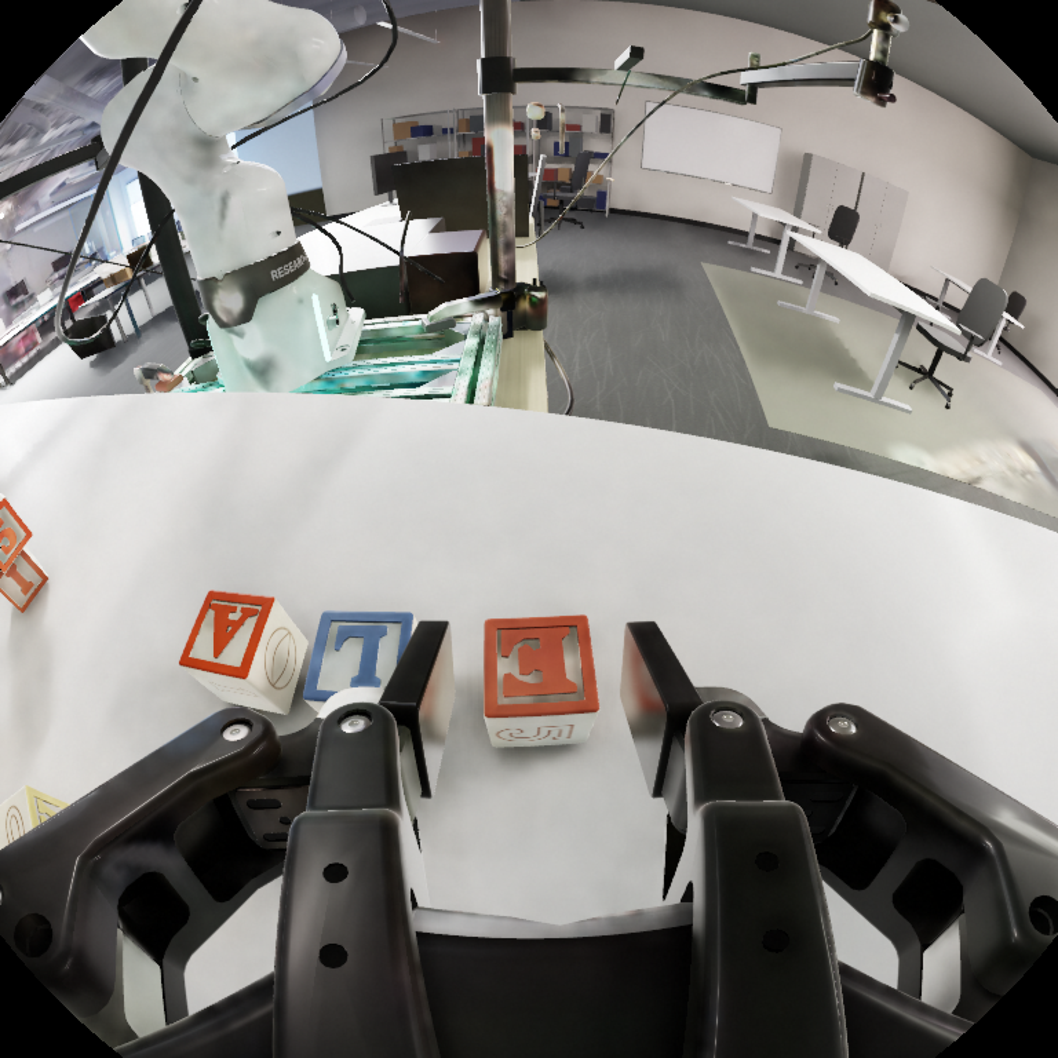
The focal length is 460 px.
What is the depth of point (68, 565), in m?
0.172
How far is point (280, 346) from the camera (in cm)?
38.8
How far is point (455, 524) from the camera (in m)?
0.194
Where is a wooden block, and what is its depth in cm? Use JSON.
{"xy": [532, 704], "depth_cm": 11.1}
